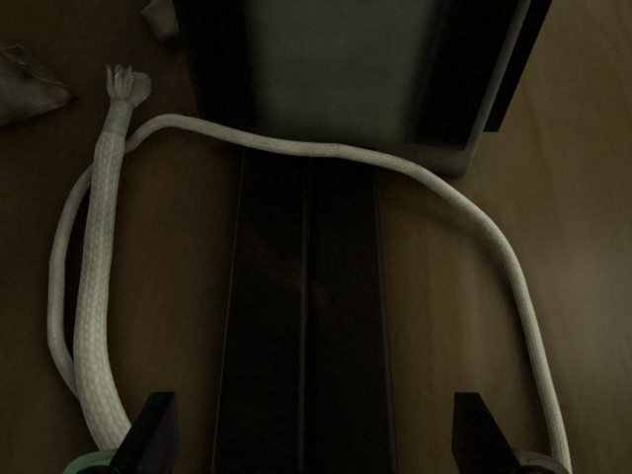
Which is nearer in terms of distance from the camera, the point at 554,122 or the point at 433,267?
the point at 433,267

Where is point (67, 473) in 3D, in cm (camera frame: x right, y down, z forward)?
(-6.0, 5.8, 13.1)

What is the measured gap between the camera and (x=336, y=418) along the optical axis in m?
0.197

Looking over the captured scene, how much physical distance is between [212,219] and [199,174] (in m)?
0.029

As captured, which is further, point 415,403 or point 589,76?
point 589,76

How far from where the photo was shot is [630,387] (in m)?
0.218

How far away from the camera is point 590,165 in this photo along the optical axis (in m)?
0.280

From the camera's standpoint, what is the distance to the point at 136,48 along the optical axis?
327mm

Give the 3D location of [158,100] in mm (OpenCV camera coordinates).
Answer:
(-89, -77, 304)

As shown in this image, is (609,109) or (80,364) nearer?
(80,364)

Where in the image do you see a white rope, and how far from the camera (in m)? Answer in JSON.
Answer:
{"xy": [89, 353], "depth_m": 0.208}

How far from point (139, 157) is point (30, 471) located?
0.153 meters

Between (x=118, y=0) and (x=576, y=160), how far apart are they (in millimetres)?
297

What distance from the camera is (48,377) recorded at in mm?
220

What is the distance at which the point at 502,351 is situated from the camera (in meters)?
0.227

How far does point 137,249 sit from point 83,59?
0.468ft

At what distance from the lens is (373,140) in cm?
26.2

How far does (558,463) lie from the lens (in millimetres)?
136

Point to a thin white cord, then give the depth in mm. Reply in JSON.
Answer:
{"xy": [483, 221], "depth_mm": 248}
